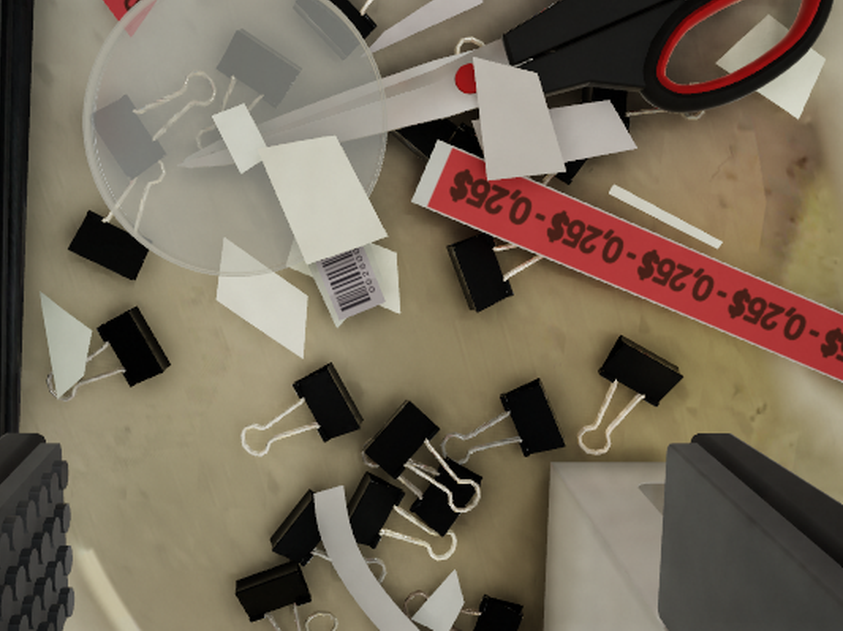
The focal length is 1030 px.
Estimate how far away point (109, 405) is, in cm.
38.2
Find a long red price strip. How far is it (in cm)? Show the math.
Pixel: (544, 219)
Opposite edges: (627, 290), (651, 232)
Size in the image = √((651 − 627)² + (290 − 232)²) = 63 px
Physical size ≈ 2.2 cm
Distance from the camera = focal length × physical size / size in the image = 1030 × 2.2 / 63 = 36.0 cm
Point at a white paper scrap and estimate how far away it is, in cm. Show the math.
Pixel: (344, 215)
Opposite edges: (300, 141), (347, 251)
Size in the image = √((347 − 300)² + (251 − 141)²) = 120 px
Physical size ≈ 4.0 cm
Distance from the camera = focal length × physical size / size in the image = 1030 × 4.0 / 120 = 34.3 cm
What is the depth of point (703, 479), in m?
0.100
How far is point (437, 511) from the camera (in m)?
0.382
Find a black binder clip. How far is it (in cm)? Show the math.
Pixel: (653, 375)
Opposite edges: (589, 453), (653, 352)
Size in the image = √((653 − 589)² + (453 − 352)²) = 120 px
Physical size ≈ 4.5 cm
Distance from the camera = focal length × physical size / size in the image = 1030 × 4.5 / 120 = 38.6 cm
